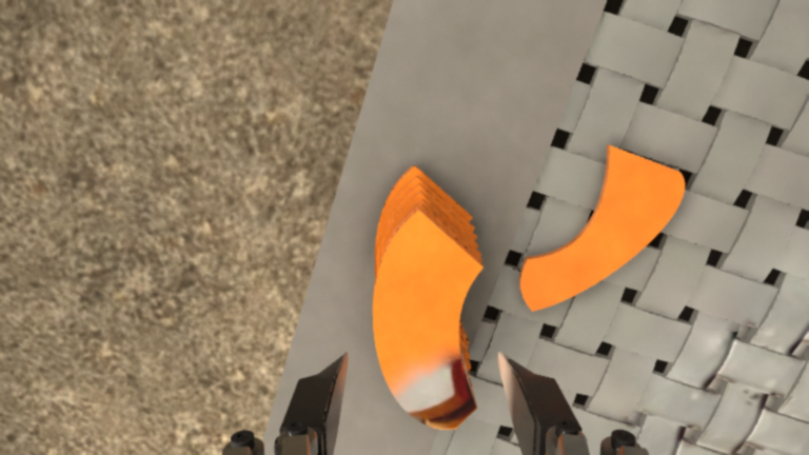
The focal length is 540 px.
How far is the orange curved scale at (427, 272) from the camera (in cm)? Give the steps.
Real span: about 4.0 cm
Edges: (372, 316), (459, 320)
Span in pixels = sqrt((459 - 372)^2 + (320 - 316)^2) = 87 px
Depth = focal length * real span / span in pixels = 540 * 4.0 / 87 = 24.8 cm
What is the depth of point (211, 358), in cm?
72.6
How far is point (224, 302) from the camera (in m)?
0.70
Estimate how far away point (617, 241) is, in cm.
27.6
